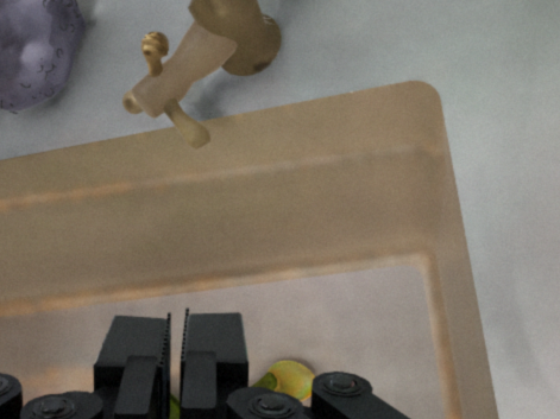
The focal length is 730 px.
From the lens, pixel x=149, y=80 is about 28 centimetres away.
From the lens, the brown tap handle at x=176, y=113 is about 29 centimetres away.
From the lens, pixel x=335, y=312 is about 48 centimetres away.
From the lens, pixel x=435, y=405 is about 44 centimetres away.
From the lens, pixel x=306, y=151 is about 35 centimetres away.
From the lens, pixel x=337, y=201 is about 40 centimetres away.
